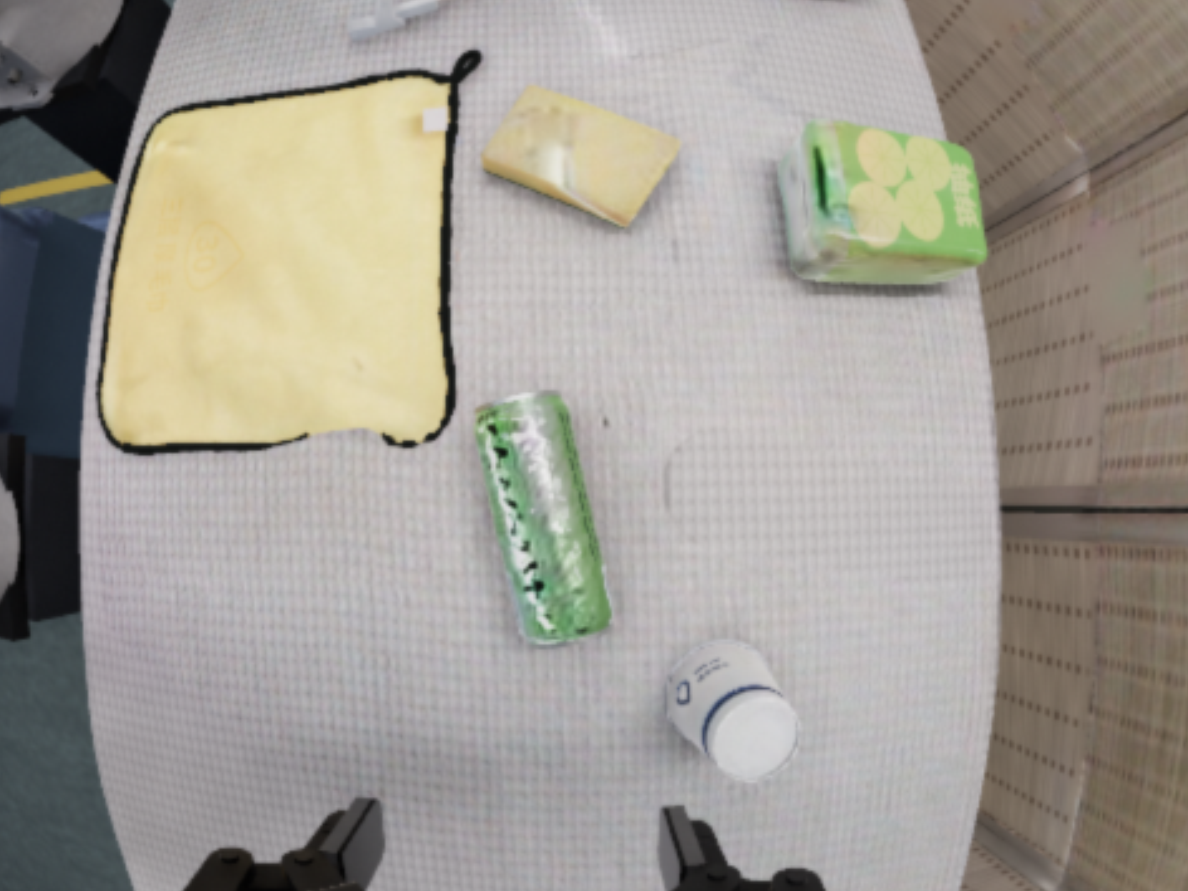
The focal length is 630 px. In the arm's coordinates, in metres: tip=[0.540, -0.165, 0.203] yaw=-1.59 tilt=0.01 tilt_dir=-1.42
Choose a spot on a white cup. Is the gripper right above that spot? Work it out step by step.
White cup: at (733, 680)
Where the gripper would land: (540, 657)
Gap right in the image: about 0.110 m
Gap up in the image: about -0.003 m
Image right, in the arm's axes = (cos(yaw), sin(yaw)) = (cos(-1.59), sin(-1.59)) = (-0.019, -1.000)
Image up, in the arm's axes = (-sin(yaw), cos(yaw)) = (1.000, -0.019)
Move = gap right * image right + gap up * image up = 0.110 * (-0.019, -1.000) + (-0.003) * (1.000, -0.019) = (-0.005, -0.110) m
Target = tip + move = (0.540, -0.165) + (-0.005, -0.110) = (0.535, -0.275) m
Length of the move = sqrt((-0.005)^2 + (-0.110)^2) = 0.110 m
Lined up (within 0.02 m)? 0.110 >= 0.02, so no
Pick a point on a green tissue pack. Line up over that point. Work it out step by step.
Green tissue pack: at (892, 192)
Where the gripper would land: (540, 657)
Gap right in the image: about 0.224 m
Gap up in the image: about 0.289 m
Image right, in the arm's axes = (cos(yaw), sin(yaw)) = (cos(-1.59), sin(-1.59)) = (-0.019, -1.000)
Image up, in the arm's axes = (-sin(yaw), cos(yaw)) = (1.000, -0.019)
Move = gap right * image right + gap up * image up = 0.224 * (-0.019, -1.000) + 0.289 * (1.000, -0.019) = (0.285, -0.229) m
Target = tip + move = (0.540, -0.165) + (0.285, -0.229) = (0.825, -0.394) m
Length of the move = sqrt(0.285^2 + (-0.229)^2) = 0.366 m
Lined up already (within 0.02 m)? 0.366 >= 0.02, so no
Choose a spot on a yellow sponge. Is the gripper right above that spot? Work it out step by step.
Yellow sponge: at (582, 174)
Where the gripper would land: (540, 657)
Gap right in the image: about 0.027 m
Gap up in the image: about 0.306 m
Image right, in the arm's axes = (cos(yaw), sin(yaw)) = (cos(-1.59), sin(-1.59)) = (-0.019, -1.000)
Image up, in the arm's axes = (-sin(yaw), cos(yaw)) = (1.000, -0.019)
Move = gap right * image right + gap up * image up = 0.027 * (-0.019, -1.000) + 0.306 * (1.000, -0.019) = (0.305, -0.033) m
Target = tip + move = (0.540, -0.165) + (0.305, -0.033) = (0.845, -0.198) m
Length of the move = sqrt(0.305^2 + (-0.033)^2) = 0.307 m
Lined up (within 0.02 m)? 0.307 >= 0.02, so no
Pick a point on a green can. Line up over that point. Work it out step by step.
Green can: at (557, 547)
Where the gripper would land: (540, 657)
Gap right in the image: about 0.012 m
Gap up in the image: about 0.075 m
Image right, in the arm's axes = (cos(yaw), sin(yaw)) = (cos(-1.59), sin(-1.59)) = (-0.019, -1.000)
Image up, in the arm's axes = (-sin(yaw), cos(yaw)) = (1.000, -0.019)
Move = gap right * image right + gap up * image up = 0.012 * (-0.019, -1.000) + 0.075 * (1.000, -0.019) = (0.075, -0.013) m
Target = tip + move = (0.540, -0.165) + (0.075, -0.013) = (0.615, -0.178) m
Length of the move = sqrt(0.075^2 + (-0.013)^2) = 0.076 m
Lined up already (within 0.02 m)? 0.076 >= 0.02, so no
